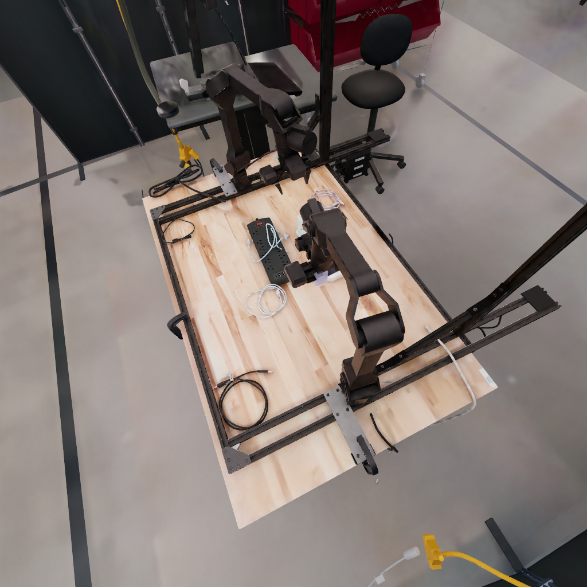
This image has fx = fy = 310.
In terms of distance to the camera, which is greater: point (405,196) or point (247,396)?
Answer: point (405,196)
In terms of distance to the camera, which is greater: the black coiled cable @ (263,392) or point (37,511)?
Answer: point (37,511)
In terms of distance to the camera, which is greater: point (238,194) or point (327,51)?
Answer: point (238,194)
In terms of distance to the camera, which is greater: point (384,286) or point (468,499)?
Answer: point (468,499)
Compute the norm of the vector from point (247,396) to the black coiled cable @ (263,392).
Answer: ~1.8 in
What is the direct line distance between point (405,196) and point (238,194)?
Answer: ~61.5 in
